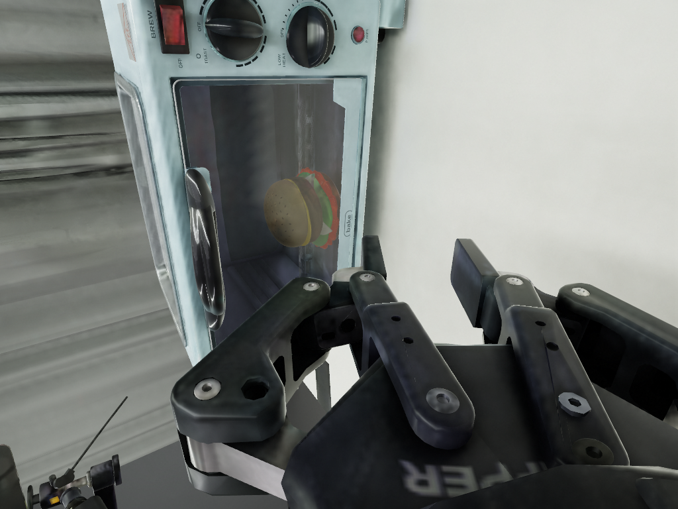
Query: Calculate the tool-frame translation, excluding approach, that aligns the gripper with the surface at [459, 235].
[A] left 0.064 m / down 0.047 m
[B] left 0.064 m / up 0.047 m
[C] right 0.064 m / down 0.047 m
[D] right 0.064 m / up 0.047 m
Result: [C]
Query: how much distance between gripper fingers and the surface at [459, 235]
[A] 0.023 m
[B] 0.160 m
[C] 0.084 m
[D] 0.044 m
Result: [B]
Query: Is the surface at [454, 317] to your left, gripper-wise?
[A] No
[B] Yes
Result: [A]
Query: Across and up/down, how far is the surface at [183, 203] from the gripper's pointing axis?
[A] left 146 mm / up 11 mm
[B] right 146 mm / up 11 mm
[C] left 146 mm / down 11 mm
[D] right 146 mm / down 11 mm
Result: [C]
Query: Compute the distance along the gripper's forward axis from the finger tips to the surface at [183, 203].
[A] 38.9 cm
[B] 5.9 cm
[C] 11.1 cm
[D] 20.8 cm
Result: [C]
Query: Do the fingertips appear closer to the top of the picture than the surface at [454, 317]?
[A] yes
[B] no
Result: [A]
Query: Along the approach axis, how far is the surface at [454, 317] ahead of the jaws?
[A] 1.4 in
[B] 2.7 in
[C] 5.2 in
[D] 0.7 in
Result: [C]
